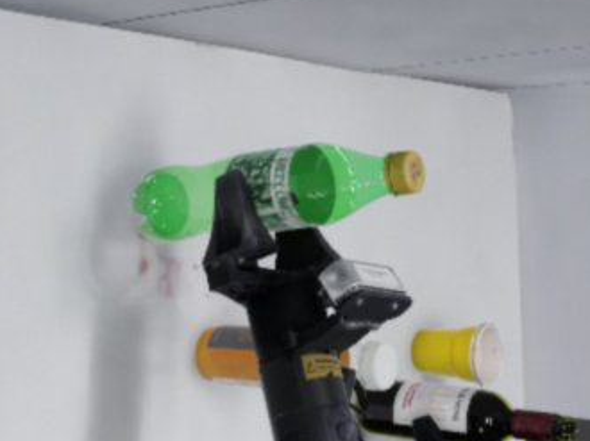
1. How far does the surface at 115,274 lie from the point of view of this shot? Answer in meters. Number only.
0.93
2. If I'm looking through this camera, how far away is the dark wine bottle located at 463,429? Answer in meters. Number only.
1.13
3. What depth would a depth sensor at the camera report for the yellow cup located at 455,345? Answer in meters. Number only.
1.28
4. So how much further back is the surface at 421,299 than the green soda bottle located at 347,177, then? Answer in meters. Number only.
0.57
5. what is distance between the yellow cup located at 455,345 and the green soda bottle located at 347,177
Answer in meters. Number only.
0.55
